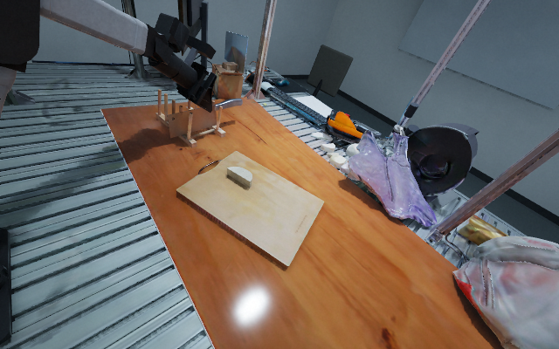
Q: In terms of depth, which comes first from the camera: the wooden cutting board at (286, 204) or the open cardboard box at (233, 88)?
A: the wooden cutting board
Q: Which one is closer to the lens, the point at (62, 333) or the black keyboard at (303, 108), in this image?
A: the point at (62, 333)
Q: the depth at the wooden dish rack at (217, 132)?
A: 76.2 cm
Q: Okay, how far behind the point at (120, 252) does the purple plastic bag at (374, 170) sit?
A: 25.3 cm
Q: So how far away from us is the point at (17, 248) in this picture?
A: 38.0 cm
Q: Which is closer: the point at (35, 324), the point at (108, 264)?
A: the point at (35, 324)
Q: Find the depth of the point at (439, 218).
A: 73.7 cm
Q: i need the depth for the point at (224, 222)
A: 49.7 cm
